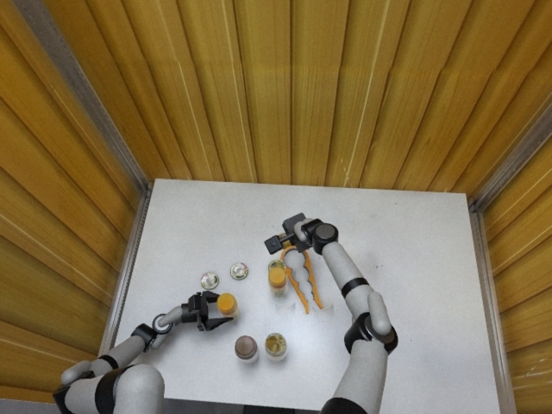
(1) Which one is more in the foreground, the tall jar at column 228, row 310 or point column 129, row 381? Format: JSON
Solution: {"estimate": "point column 129, row 381"}
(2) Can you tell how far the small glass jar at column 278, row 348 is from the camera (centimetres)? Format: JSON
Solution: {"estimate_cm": 114.3}
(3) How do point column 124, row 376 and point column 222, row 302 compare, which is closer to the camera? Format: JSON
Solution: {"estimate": "point column 124, row 376"}
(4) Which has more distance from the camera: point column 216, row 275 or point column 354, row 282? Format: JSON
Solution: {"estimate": "point column 216, row 275"}
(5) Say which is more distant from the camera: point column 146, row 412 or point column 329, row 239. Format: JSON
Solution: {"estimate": "point column 329, row 239"}
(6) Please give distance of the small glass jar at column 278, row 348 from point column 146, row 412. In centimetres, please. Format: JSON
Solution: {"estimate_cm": 50.7}
